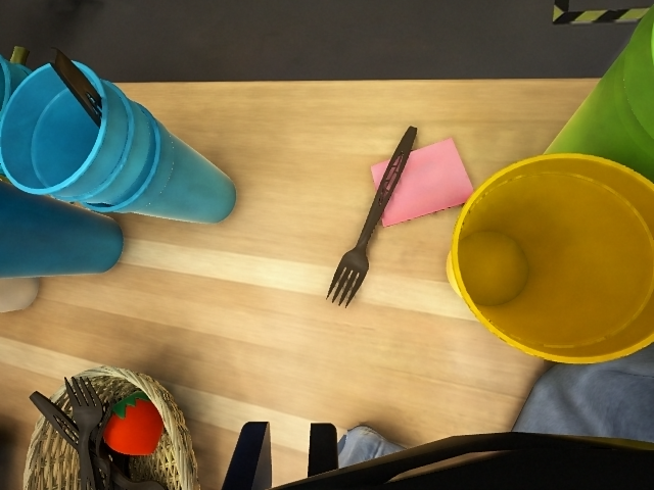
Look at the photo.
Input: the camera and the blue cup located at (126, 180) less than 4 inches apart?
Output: no
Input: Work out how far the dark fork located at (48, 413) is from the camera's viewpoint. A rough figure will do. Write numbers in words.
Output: ten inches
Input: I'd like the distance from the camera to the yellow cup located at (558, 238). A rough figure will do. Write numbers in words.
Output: eight inches
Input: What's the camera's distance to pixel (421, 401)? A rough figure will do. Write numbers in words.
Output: ten inches
